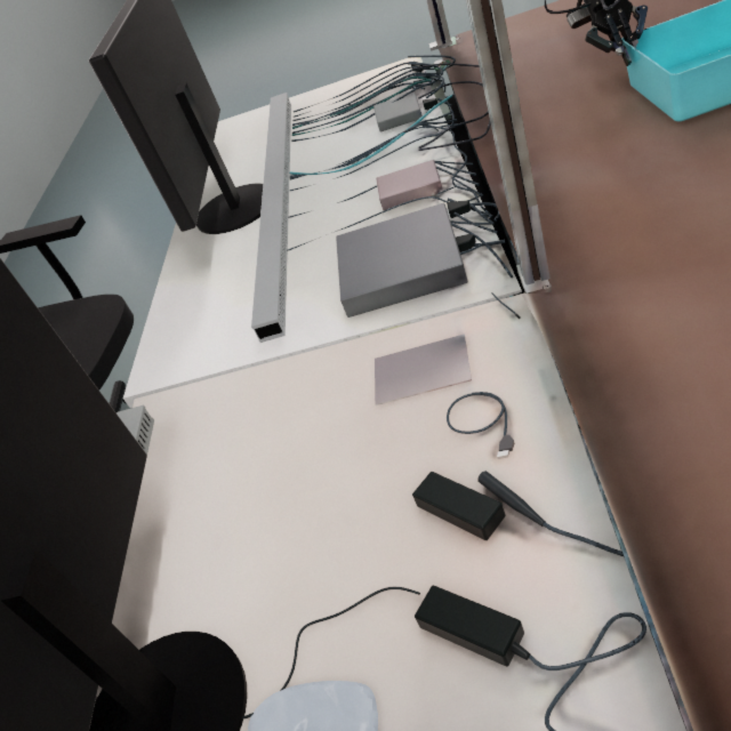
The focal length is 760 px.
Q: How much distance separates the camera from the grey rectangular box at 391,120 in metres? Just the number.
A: 1.84
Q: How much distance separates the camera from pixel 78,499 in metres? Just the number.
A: 0.83
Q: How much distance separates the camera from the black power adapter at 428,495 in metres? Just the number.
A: 0.96
